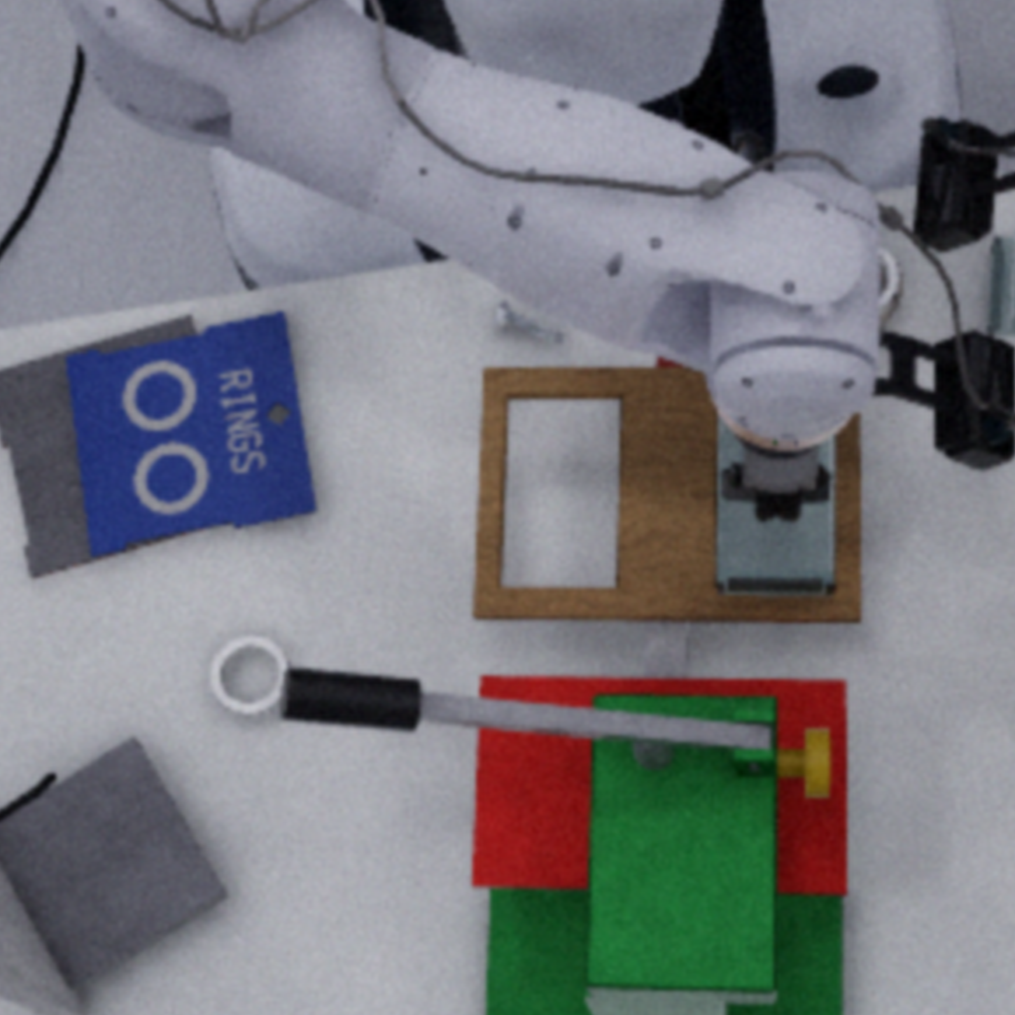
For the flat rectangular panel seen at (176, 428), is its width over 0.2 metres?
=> No.
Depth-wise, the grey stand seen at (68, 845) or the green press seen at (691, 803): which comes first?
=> The green press.
